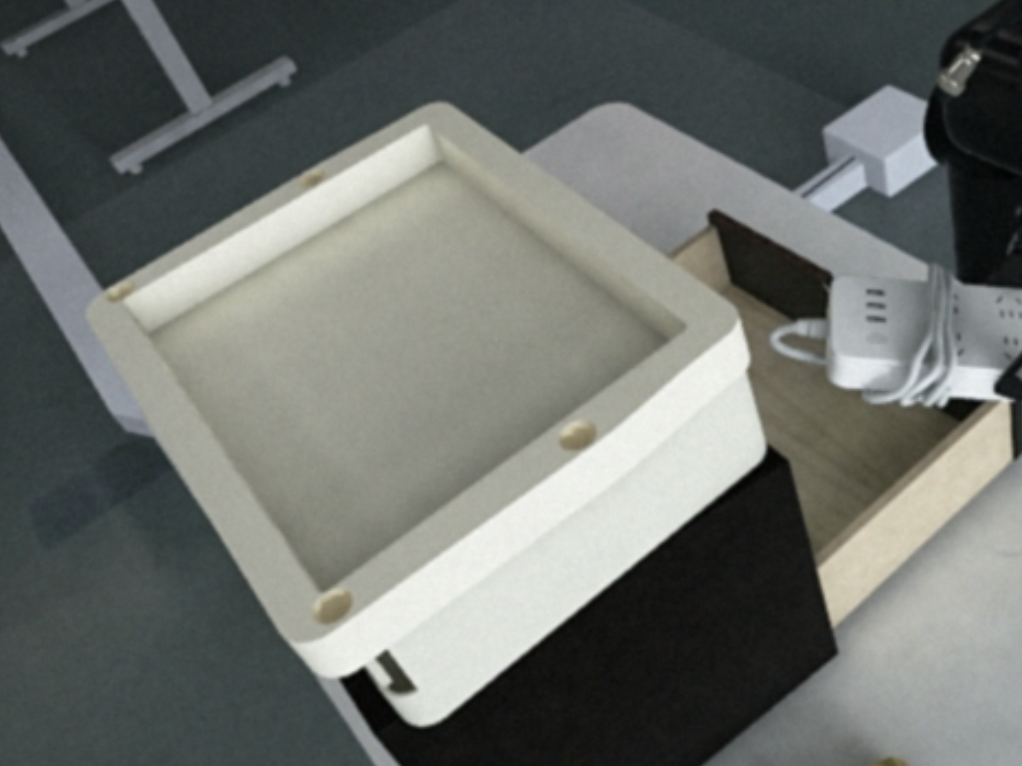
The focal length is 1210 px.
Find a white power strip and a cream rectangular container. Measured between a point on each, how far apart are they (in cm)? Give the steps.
White power strip: pixel (981, 334), depth ≈ 74.9 cm
Cream rectangular container: pixel (487, 363), depth ≈ 67.4 cm
Difference in the image plane ≈ 29.4 cm
Depth difference = 74.9 − 67.4 = 7.5 cm
Total distance = √(difference in the image plane² + depth difference²) = √(29.4² + 7.5²) = 30.3 cm
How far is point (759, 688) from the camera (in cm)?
78.3
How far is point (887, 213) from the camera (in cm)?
227.4
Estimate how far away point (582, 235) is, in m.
0.684
